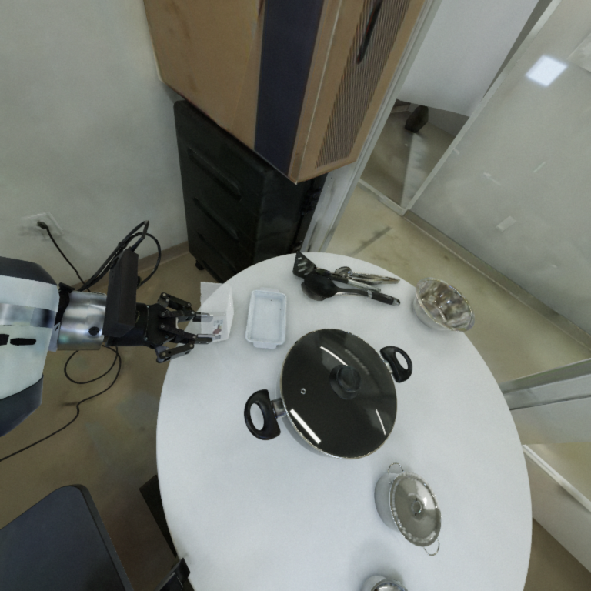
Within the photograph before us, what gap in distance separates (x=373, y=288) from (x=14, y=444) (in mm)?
1483

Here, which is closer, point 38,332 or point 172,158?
point 38,332

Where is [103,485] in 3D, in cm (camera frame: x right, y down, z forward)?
(-73.9, 73.0, 89.3)

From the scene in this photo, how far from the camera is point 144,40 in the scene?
2.606ft

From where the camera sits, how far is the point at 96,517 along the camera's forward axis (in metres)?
0.31

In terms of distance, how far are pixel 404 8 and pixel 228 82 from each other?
1.495 feet

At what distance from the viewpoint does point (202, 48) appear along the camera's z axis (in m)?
0.65

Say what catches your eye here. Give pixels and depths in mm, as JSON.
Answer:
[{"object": "white rectangular tray", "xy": [273, 325], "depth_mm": 623}, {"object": "clear plastic container", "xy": [215, 322], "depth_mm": 477}, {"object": "black pot", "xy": [274, 405], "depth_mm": 424}, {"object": "large steel bowl", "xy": [429, 299], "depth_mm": 817}]

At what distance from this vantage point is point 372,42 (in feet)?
1.69

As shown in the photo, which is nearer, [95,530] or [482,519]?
[95,530]

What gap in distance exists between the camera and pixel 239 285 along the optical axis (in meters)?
0.67

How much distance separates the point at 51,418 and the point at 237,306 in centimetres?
104.0

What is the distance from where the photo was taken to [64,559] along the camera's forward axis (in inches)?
10.98

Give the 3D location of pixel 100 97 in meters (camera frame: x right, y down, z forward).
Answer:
(-0.683, -0.694, 0.813)

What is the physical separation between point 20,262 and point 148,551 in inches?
44.75

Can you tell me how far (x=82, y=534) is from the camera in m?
0.29

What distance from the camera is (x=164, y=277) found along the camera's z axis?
4.786ft

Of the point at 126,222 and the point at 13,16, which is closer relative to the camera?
the point at 13,16
